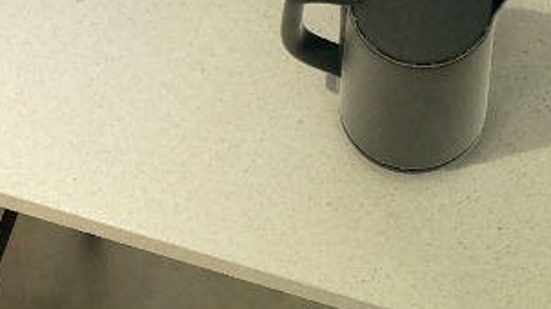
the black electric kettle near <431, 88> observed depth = 2.76 m
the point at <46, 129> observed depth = 2.95 m
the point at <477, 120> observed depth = 2.90 m
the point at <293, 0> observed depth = 2.76 m
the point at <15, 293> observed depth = 3.76 m
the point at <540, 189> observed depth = 2.93 m
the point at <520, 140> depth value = 2.95 m
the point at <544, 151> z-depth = 2.95 m
